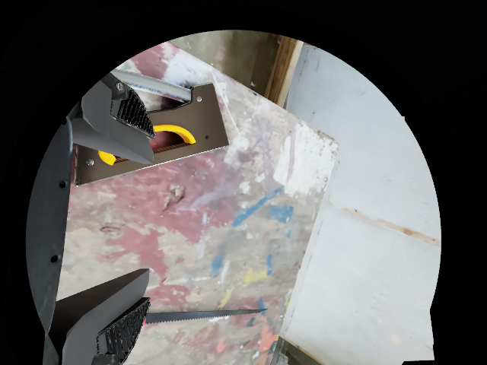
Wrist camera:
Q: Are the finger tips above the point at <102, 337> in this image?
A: Yep.
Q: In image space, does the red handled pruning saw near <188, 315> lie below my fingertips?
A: Yep.
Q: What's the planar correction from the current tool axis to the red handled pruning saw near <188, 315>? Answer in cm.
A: 2 left; 15 down
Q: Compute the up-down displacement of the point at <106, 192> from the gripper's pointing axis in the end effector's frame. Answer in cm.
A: 2 up
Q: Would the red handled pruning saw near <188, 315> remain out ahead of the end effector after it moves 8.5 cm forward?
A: Yep.
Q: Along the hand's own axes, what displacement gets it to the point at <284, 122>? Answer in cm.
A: 13 right; 14 up; 15 forward
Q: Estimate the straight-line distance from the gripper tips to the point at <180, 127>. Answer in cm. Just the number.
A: 10
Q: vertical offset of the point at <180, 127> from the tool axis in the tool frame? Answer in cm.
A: 10 up
